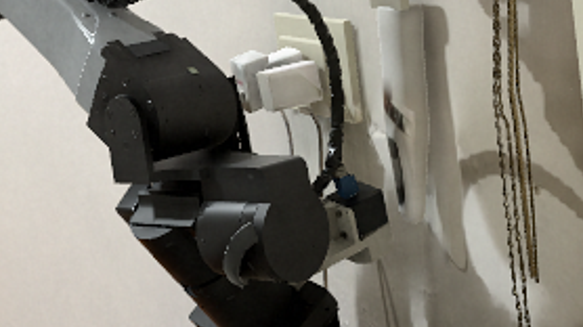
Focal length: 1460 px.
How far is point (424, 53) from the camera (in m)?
0.989
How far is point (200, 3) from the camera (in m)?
1.308
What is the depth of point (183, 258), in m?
0.909
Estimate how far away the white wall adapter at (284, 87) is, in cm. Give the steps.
True size ≈ 4.5 cm
Endpoints: (260, 93), (318, 79)
Apparent size = √((318 - 260)² + (93 - 79)²) = 60 px
Distance from the camera = focal length · true size / apparent size = 1460 · 4.5 / 60 = 109.5 cm
